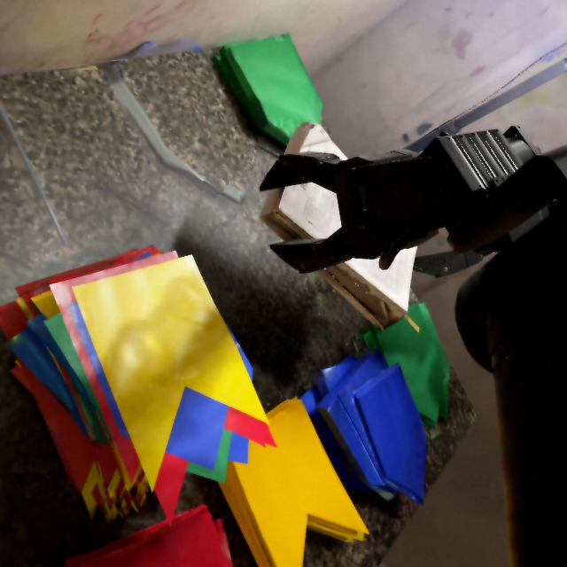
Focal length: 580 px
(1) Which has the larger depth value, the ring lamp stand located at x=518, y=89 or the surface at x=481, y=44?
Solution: The surface at x=481, y=44.
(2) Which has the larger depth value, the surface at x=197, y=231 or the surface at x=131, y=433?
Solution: The surface at x=197, y=231.
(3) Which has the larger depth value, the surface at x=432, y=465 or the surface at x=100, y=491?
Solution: The surface at x=432, y=465.
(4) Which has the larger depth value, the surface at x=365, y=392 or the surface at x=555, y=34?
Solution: The surface at x=555, y=34.
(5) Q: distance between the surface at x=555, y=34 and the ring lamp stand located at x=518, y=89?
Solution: Approximately 16.1 cm.
